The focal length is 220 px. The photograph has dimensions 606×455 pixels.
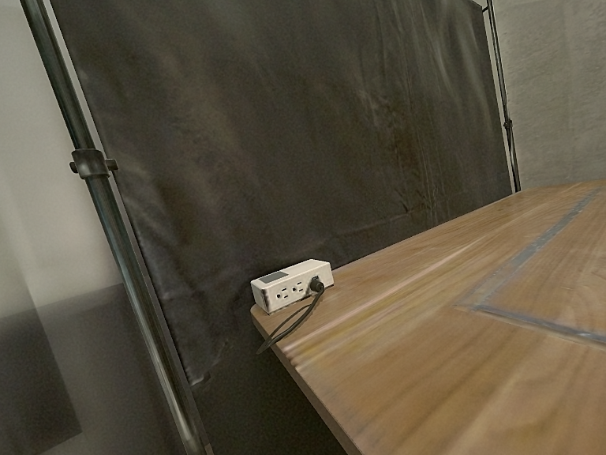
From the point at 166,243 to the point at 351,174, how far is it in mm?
409

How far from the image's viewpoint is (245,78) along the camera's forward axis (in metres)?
0.378

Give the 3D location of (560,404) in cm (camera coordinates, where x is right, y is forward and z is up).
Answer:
(17.6, 14.9, -12.1)

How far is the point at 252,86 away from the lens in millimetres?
384

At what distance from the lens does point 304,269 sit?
0.403 m

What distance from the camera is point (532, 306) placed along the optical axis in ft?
0.819

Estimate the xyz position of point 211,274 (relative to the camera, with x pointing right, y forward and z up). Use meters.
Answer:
(-0.156, 0.369, -0.080)

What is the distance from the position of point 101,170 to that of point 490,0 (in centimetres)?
156.6

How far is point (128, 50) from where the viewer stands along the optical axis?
30.8 cm

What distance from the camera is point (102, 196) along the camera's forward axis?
0.872 feet

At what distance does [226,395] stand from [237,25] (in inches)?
25.14

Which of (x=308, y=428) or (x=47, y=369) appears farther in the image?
(x=47, y=369)

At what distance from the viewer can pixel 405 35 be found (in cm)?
65.3

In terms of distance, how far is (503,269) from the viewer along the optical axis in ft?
1.131

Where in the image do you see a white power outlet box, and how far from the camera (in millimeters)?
(275, 291), 361 millimeters

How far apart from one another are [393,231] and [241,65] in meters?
0.518

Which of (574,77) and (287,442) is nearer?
(287,442)
